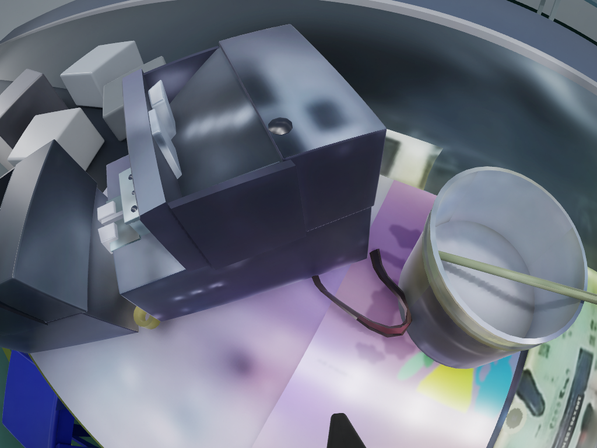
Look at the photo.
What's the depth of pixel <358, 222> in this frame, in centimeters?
about 21.3 centimeters

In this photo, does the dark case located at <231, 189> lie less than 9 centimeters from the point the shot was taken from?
nope

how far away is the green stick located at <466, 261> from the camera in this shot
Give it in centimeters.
about 19.9 centimeters

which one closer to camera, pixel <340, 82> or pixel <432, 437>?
pixel <340, 82>

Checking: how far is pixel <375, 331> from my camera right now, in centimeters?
about 20.4 centimeters

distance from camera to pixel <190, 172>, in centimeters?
about 17.5 centimeters

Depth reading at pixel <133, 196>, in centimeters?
about 18.9 centimeters

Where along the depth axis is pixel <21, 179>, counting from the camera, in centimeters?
about 16.3 centimeters

